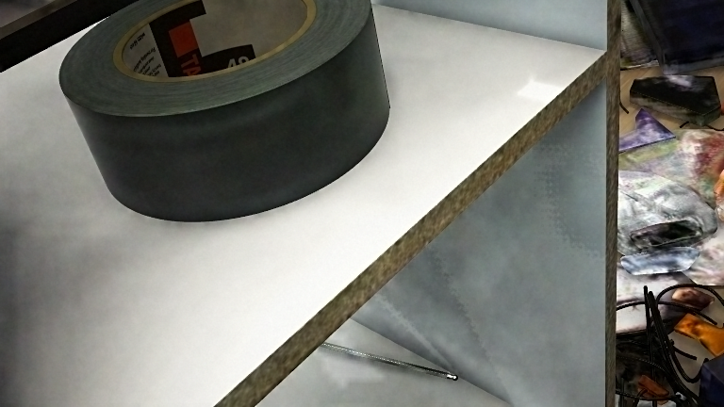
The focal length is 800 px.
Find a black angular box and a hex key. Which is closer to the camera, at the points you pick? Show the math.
Black angular box: pixel (699, 102), depth ≈ 132.8 cm
Hex key: pixel (378, 357), depth ≈ 62.4 cm
Depths: 62.4 < 132.8
Closer: hex key
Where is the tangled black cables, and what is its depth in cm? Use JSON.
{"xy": [651, 367], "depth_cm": 92.1}
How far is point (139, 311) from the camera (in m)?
0.270
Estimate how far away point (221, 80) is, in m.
0.286
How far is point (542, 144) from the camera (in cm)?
40.8
